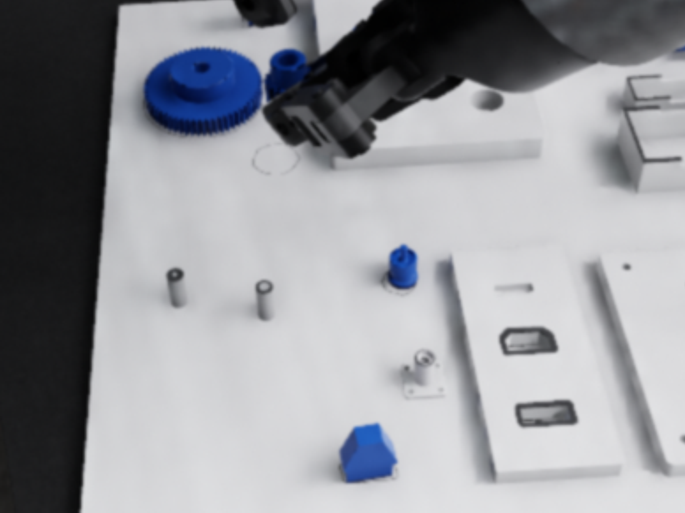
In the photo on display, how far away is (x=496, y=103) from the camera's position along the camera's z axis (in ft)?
2.020

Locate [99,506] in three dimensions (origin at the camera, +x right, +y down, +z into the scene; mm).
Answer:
(-94, 97, 466)

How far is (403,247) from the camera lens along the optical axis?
0.528 m

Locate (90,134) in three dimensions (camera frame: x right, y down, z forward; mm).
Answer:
(-132, -64, 622)

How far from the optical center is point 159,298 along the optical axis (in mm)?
537

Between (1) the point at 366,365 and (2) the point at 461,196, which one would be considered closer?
(1) the point at 366,365

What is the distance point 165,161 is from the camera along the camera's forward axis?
23.55 inches

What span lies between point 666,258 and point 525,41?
20.1 cm

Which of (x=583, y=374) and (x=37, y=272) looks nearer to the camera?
(x=583, y=374)

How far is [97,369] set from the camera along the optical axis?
20.11 inches

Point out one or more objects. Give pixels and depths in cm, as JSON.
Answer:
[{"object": "large blue gear", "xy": [226, 89], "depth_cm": 61.5}, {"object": "small blue block", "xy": [369, 441], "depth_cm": 45.5}]

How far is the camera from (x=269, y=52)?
65.7cm

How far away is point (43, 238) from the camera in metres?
0.572

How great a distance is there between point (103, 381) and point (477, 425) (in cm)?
15.7

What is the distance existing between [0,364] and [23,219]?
0.089 m

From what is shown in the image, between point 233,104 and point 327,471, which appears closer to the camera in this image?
point 327,471

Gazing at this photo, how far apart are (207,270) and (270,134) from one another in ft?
0.316

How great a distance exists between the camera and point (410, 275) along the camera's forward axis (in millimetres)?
536
